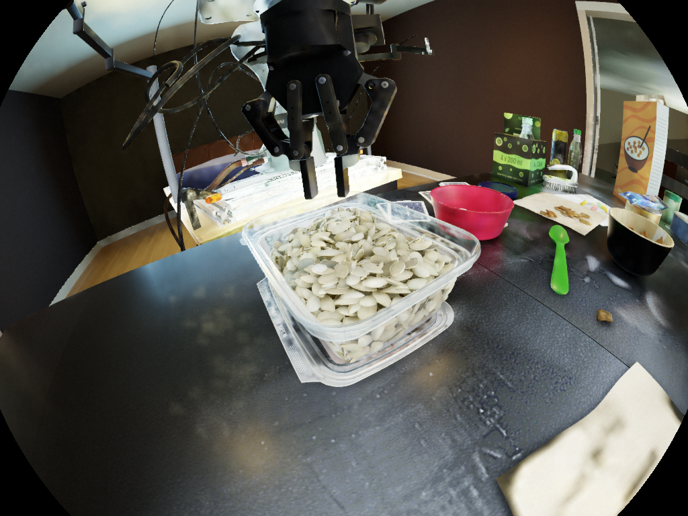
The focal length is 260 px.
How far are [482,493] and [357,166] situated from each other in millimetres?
684

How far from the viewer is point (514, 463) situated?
90 mm

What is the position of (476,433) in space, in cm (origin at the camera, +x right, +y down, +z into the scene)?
(7.8, 10.4, 11.4)

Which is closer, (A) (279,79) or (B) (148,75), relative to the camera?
(A) (279,79)

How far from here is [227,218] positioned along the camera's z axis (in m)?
0.472

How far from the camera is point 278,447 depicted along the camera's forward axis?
122mm

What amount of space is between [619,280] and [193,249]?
61.3 centimetres

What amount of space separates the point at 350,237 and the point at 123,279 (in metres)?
0.376

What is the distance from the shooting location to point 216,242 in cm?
38.4

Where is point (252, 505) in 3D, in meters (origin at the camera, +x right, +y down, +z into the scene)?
(-0.050, 0.134, 0.088)

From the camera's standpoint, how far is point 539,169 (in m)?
0.492

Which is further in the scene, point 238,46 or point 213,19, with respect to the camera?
point 238,46

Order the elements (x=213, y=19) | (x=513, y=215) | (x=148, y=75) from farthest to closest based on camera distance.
(x=148, y=75)
(x=513, y=215)
(x=213, y=19)

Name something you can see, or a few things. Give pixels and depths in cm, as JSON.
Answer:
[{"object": "box", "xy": [627, 181], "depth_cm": 37.5}, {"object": "bottle carrier", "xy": [508, 152], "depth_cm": 50.0}, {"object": "green spoon", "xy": [557, 287], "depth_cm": 19.9}]

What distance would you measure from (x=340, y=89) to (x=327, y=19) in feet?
0.193

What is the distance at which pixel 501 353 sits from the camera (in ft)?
0.525

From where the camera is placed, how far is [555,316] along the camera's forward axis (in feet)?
0.576

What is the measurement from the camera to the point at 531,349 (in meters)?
0.155
